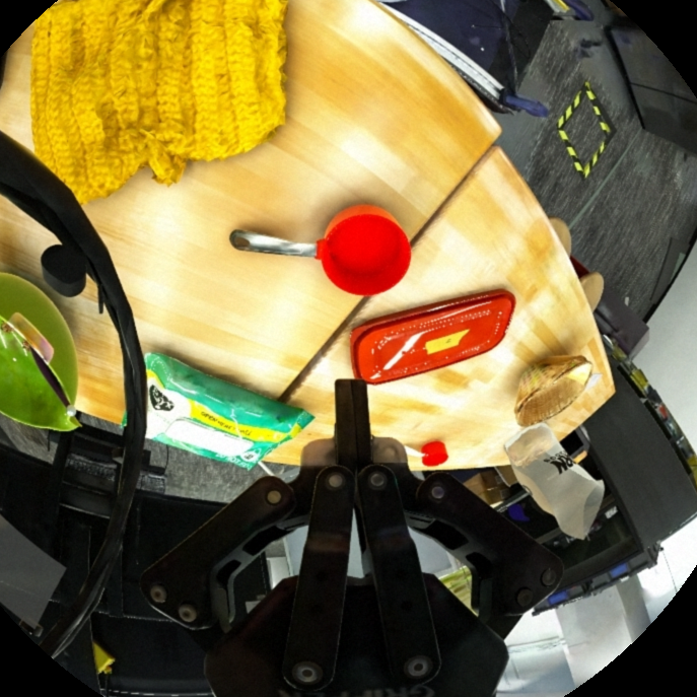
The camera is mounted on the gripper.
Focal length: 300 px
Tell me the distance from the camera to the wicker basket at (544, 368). Close to 48.4cm.
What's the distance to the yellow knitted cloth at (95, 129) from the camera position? Estimated at 10.2cm.
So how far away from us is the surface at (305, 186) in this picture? Estimated at 21.3cm.
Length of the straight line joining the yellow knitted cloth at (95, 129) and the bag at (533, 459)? It's about 111.6cm.
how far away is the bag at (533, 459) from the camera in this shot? The depth is 77.2cm.
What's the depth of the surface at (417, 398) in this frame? Somewhere near 48.3cm.
